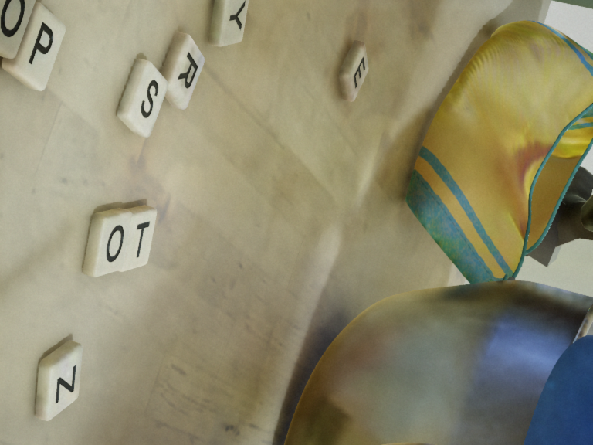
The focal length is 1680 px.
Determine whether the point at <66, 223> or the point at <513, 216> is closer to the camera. the point at <66, 223>
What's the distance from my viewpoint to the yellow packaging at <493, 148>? 84.6 cm
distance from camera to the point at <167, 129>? 53.8 cm
